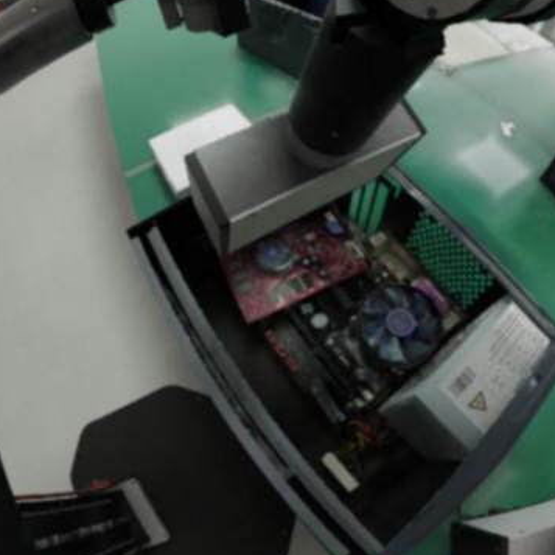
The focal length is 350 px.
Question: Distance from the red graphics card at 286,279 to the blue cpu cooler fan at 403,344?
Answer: The distance separating the blue cpu cooler fan at 403,344 and the red graphics card at 286,279 is roughly 15.6 cm.

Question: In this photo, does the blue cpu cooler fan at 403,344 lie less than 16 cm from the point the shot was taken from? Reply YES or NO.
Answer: NO.

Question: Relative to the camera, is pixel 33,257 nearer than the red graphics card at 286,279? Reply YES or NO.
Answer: NO.

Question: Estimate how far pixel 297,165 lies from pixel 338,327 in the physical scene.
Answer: The 3D distance between pixel 338,327 and pixel 297,165 comes to 26.8 cm.

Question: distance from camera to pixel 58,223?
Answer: The distance between the lens and pixel 58,223 is 148.3 cm.

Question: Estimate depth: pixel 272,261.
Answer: The camera is separated from pixel 272,261 by 42.0 cm.

